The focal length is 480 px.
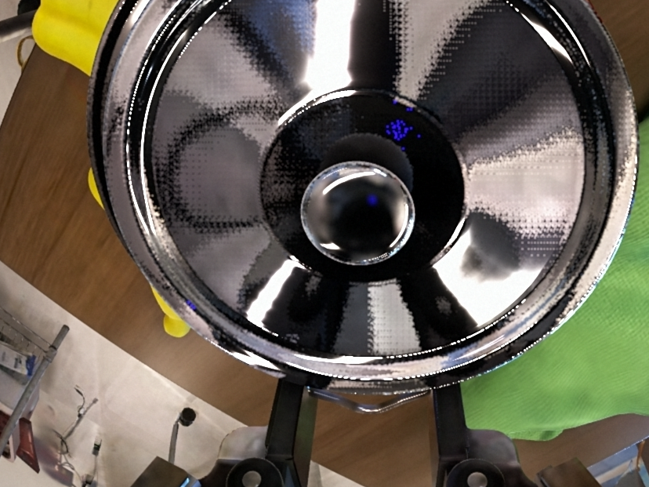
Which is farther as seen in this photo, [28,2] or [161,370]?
[28,2]

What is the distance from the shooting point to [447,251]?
0.08 metres

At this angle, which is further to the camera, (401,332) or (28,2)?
(28,2)

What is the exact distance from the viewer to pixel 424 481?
33.1 centimetres

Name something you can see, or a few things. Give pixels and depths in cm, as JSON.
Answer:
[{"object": "silver pot lid", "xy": [402, 153], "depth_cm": 7.6}]

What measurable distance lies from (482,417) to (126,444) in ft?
6.07

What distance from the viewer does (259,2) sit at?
7.0 cm

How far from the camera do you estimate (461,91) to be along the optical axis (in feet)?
0.23

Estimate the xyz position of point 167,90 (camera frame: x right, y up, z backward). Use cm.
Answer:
(-2.8, 2.7, -8.0)

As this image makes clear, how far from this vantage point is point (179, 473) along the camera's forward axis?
0.09 m

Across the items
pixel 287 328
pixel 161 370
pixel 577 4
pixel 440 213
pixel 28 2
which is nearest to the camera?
pixel 577 4

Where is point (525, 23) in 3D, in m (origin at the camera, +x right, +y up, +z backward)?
(0.030, 0.035, -0.066)

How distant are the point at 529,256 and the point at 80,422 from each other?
2.00m

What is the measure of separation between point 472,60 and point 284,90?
30 millimetres

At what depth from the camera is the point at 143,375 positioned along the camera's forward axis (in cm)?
141.9

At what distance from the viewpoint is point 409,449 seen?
12.07 inches

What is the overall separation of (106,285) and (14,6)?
0.96 meters

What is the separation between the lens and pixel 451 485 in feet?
0.28
